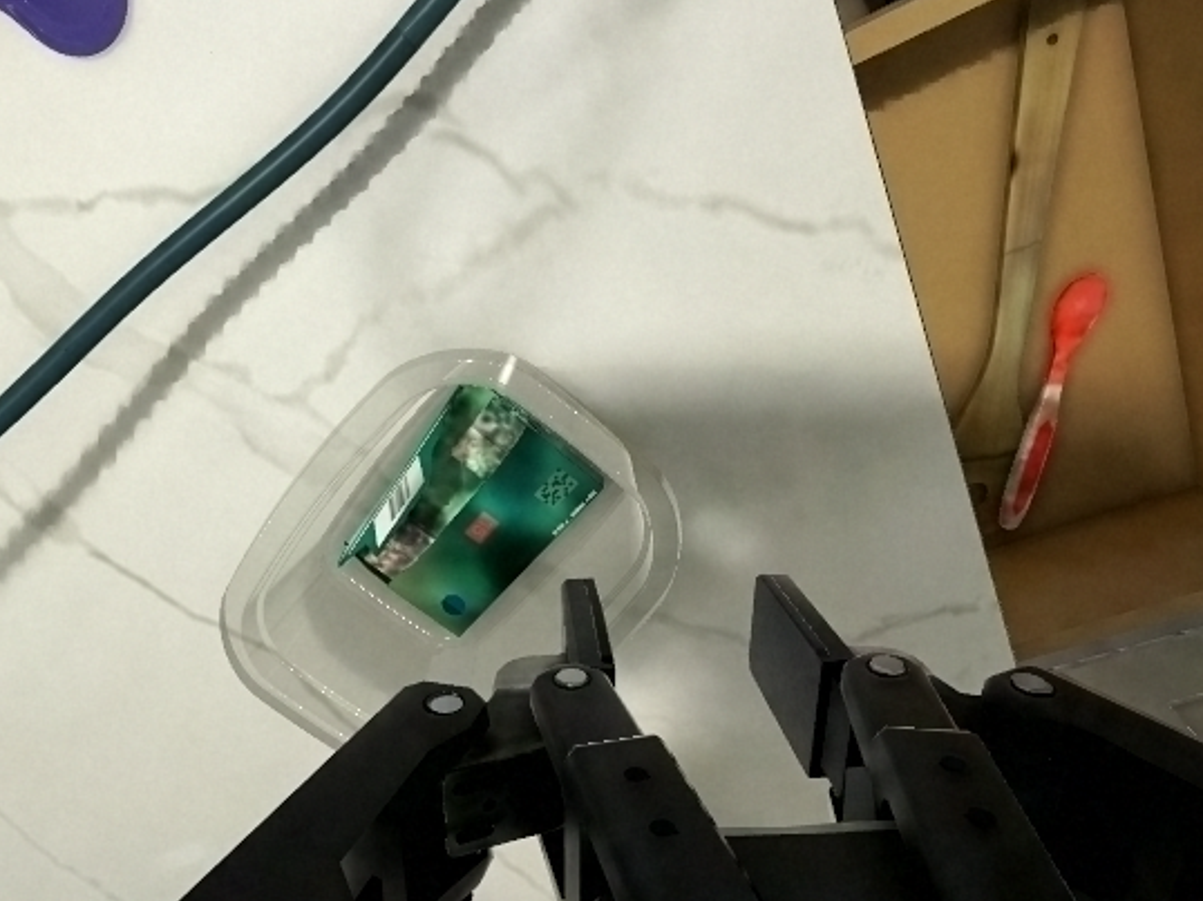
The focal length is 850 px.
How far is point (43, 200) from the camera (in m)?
0.30
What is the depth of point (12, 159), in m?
0.29
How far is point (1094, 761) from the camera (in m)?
0.11
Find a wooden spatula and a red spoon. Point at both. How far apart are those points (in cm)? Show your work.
Wooden spatula: pixel (1038, 144), depth ≈ 41.5 cm
Red spoon: pixel (1074, 302), depth ≈ 45.2 cm
Gap across the image ≈ 7.9 cm
Depth gap = 45.2 − 41.5 = 3.7 cm
Straight-line distance = √(gap across the image² + depth gap²) = √(7.9² + 3.7²) = 8.7 cm
